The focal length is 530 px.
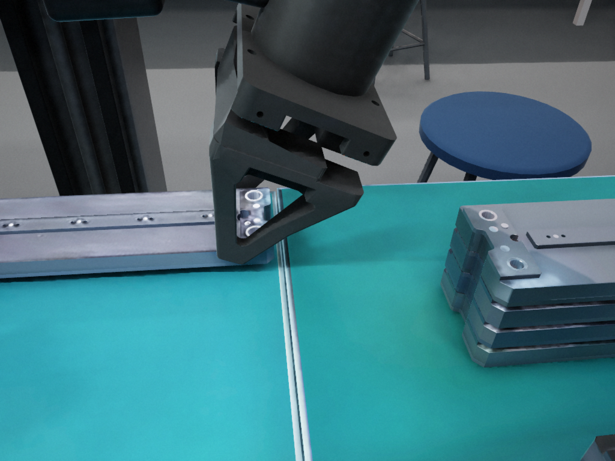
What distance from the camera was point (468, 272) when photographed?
0.244 metres

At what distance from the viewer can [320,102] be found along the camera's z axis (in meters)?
0.203

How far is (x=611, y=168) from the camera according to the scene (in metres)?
1.763

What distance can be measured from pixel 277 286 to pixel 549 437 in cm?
13.7

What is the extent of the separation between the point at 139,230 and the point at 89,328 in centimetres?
5.6

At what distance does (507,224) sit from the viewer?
231mm

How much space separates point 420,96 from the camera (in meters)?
2.144

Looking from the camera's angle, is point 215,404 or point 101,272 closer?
point 215,404

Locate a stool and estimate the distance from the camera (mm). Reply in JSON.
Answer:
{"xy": [534, 140], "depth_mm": 989}

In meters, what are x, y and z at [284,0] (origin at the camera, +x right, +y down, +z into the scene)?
(-0.009, -0.087, 0.203)

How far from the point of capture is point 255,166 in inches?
8.22

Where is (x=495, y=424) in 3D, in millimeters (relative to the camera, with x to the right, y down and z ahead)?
(76, 78, 215)

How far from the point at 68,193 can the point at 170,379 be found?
1.426ft

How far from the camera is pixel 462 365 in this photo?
237mm

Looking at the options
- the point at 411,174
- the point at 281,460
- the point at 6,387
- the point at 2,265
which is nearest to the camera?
the point at 281,460

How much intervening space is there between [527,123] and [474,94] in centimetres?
14.5

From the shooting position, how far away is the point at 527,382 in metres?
0.231

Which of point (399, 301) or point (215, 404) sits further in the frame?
point (399, 301)
